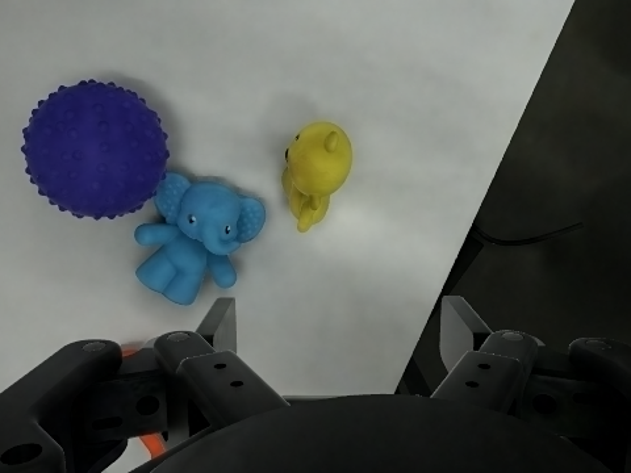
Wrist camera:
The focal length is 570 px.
How far off is the yellow toy animal at <314, 154> from whoever took this picture in metres?

Estimated at 0.330 m.

What is the distance between the yellow toy animal at <314, 154> and the surface at <450, 251>, measured point to point in metres?

About 0.150 m apart.

Is the purple ball at <86, 162> at a shallower depth than the light blue toy at <186, 250>?

yes

Checking: how far is the surface at <526, 126> from my camera right now in metres?

Roughly 1.041 m.

distance from camera to the surface at <579, 138> in metres?

1.050 m from the camera.

Looking at this photo, what's the depth of the surface at <201, 5> in metres?

Depth: 0.381 m.

Distance of the surface at <375, 386> from the lens in metres?

Roughly 0.442 m from the viewpoint.

how far away is the light blue toy at <186, 250> from the purple ball at <86, 162>
(in metres)

Roughly 0.094 m.

